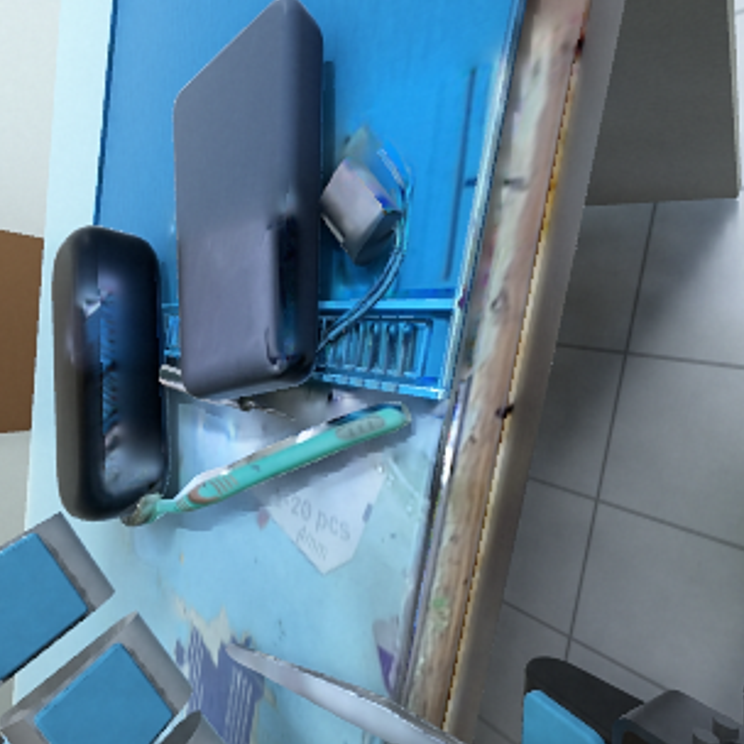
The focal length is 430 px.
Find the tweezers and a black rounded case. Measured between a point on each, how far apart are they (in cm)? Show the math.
Tweezers: pixel (302, 679), depth ≈ 15.4 cm
Black rounded case: pixel (106, 383), depth ≈ 20.2 cm
Offset in the image plane ≈ 14.3 cm
Depth offset = 20.2 − 15.4 = 4.8 cm
Total distance = √(offset in the image plane² + depth offset²) = √(14.3² + 4.8²) = 15.1 cm
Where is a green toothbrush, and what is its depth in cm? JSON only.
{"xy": [358, 422], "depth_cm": 13.2}
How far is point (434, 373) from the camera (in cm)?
12.2
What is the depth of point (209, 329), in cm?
16.1
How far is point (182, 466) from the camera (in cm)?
22.5
